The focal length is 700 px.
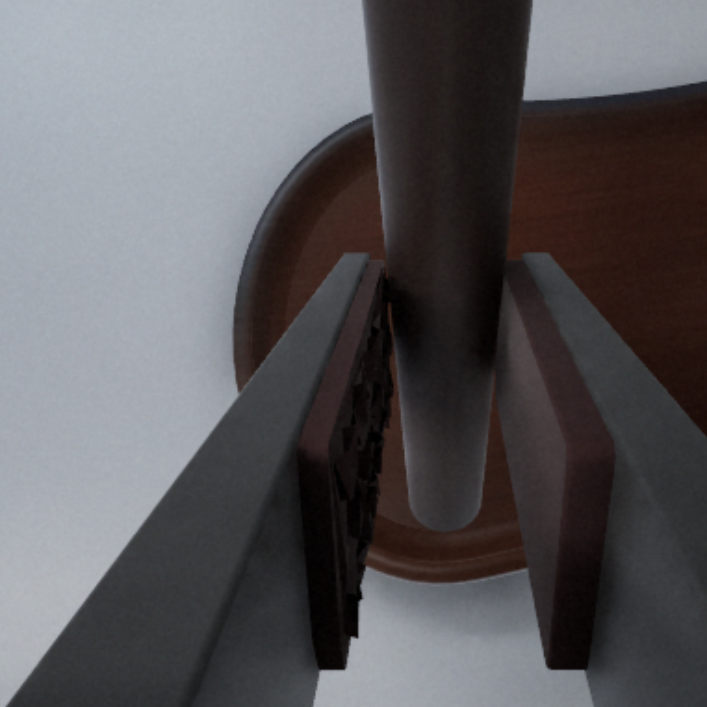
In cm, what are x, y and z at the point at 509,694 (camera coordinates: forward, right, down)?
(18.1, 4.3, 9.5)

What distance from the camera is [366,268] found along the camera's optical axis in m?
0.09

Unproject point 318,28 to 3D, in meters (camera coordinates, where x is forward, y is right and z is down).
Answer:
(0.240, -0.010, -0.102)

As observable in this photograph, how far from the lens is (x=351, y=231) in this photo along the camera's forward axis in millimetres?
207

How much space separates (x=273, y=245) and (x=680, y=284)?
0.11 m

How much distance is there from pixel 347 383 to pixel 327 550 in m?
0.01

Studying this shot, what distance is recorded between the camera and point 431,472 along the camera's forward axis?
11.8cm

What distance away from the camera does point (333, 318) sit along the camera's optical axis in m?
0.07

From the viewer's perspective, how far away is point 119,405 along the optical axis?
22.1 cm

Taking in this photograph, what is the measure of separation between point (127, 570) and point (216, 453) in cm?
1.1

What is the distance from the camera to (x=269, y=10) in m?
0.24

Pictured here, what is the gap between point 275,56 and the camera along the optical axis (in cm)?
24.1

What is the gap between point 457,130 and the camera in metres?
0.07

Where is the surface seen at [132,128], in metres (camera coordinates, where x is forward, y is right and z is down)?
(0.243, -0.069, -0.070)

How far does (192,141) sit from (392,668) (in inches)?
6.82

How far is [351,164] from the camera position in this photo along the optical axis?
21.1 cm

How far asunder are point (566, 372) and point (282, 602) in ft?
0.09
